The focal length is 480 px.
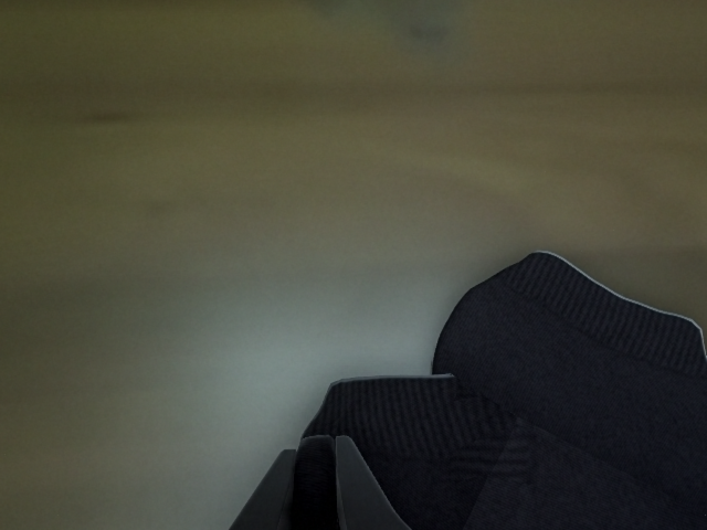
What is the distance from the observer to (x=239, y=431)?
13.5 cm

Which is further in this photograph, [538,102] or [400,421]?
[538,102]

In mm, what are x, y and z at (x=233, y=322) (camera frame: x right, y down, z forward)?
(-37, 18, 148)

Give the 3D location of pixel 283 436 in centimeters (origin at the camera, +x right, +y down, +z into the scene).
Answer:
(-2.0, 4.9, 13.5)

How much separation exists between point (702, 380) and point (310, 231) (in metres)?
0.127

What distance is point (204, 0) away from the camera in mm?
204

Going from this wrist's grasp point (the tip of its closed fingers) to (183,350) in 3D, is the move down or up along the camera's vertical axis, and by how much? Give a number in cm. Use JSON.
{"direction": "up", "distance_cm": 1.9}

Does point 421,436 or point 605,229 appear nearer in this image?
point 421,436

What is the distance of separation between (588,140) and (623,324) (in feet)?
0.245

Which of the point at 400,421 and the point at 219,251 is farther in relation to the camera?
the point at 219,251

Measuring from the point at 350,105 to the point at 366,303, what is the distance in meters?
0.081

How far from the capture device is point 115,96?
0.595 feet

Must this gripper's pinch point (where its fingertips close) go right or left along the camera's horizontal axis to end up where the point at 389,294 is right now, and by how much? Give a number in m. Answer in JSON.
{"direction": "right", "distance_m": 0.020}

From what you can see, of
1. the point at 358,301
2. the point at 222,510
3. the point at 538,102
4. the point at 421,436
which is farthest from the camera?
the point at 538,102

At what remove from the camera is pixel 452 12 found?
206 mm

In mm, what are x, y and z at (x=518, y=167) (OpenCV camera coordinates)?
(61, -36, 175)

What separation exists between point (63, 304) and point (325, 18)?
0.495 feet

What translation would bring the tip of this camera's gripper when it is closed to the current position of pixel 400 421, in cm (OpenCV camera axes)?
(1.9, -0.9, 0.3)

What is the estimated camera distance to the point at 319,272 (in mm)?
155

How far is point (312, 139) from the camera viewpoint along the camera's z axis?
17.6 centimetres

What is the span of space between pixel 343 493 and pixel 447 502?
0.031 m

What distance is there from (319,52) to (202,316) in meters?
0.117

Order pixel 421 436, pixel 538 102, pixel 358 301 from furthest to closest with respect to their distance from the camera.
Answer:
1. pixel 538 102
2. pixel 358 301
3. pixel 421 436

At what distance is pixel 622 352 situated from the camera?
0.143 meters

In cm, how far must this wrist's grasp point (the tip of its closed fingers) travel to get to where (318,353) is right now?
4.3

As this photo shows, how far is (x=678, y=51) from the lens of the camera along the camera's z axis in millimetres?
202

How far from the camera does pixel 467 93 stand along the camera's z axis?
188 mm
